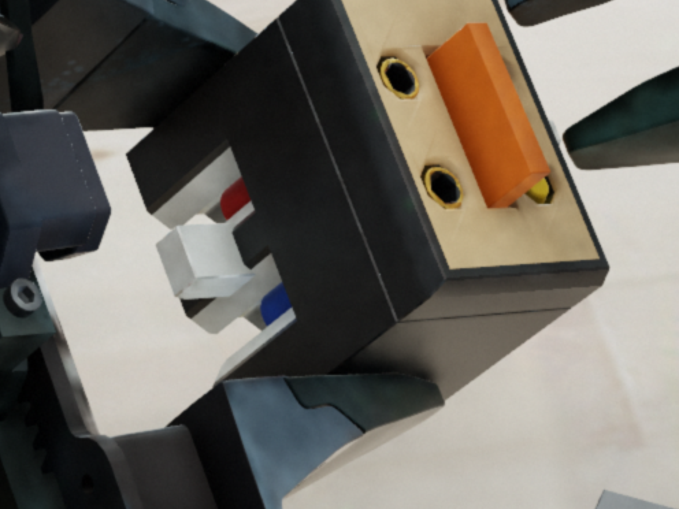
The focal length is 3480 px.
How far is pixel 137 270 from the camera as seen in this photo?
677mm

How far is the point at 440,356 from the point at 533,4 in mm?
63

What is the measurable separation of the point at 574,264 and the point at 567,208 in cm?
1.1

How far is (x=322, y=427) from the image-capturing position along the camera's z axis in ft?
1.77

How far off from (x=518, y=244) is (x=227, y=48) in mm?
61

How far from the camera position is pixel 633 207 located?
0.69 meters

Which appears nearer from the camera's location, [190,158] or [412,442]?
[190,158]

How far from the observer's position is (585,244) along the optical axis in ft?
1.86

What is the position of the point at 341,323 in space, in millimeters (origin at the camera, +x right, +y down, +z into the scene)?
(0, 11, 558)

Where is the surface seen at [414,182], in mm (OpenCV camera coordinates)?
(12, -11, 548)

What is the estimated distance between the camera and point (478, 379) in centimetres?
64.9

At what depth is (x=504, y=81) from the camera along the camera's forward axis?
55.8 cm

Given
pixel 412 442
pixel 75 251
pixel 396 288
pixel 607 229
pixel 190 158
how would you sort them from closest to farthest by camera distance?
pixel 75 251 → pixel 396 288 → pixel 190 158 → pixel 412 442 → pixel 607 229

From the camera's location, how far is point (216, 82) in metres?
0.58

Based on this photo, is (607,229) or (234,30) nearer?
(234,30)

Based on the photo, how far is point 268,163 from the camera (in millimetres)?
569
